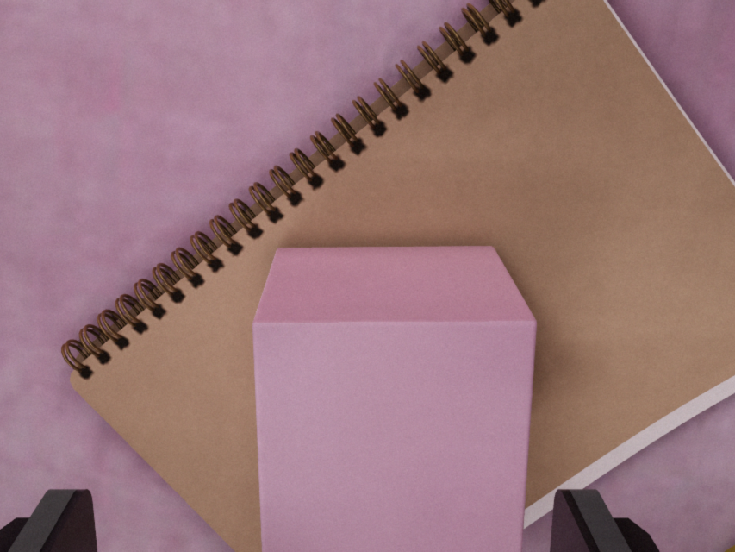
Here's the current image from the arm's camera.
Checking the spot at (216, 54) against the spot at (37, 484), the farther from the camera turns out to be the spot at (37, 484).
The camera sees the spot at (206, 427) at a depth of 11 inches.
From where the picture was taken, the spot at (731, 232) is about 10 inches away.
As for the spot at (198, 39) and the spot at (699, 505), the farther away is the spot at (699, 505).
From the lens, the spot at (157, 434) is about 11 inches away.
